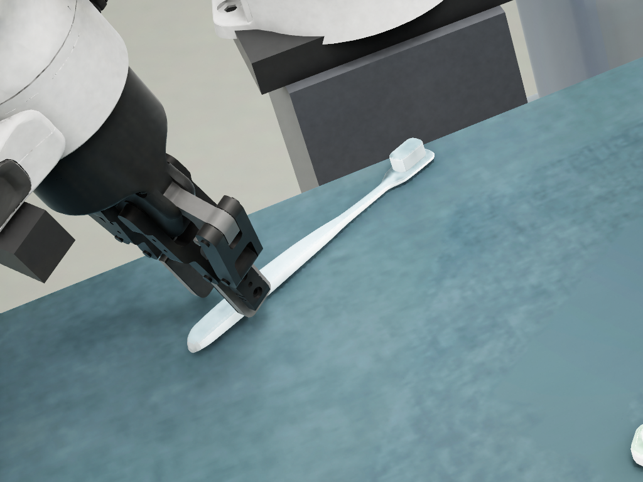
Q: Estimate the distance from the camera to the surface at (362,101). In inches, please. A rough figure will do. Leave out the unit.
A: 55
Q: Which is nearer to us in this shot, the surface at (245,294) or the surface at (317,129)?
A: surface at (245,294)
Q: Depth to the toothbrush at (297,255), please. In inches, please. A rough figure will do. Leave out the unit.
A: 48
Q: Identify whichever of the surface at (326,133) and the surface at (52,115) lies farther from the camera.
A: surface at (326,133)
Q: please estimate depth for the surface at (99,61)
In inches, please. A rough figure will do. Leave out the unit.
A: 41
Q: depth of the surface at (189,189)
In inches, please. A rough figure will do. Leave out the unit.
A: 44
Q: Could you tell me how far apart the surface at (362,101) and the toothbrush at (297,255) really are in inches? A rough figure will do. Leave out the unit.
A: 8
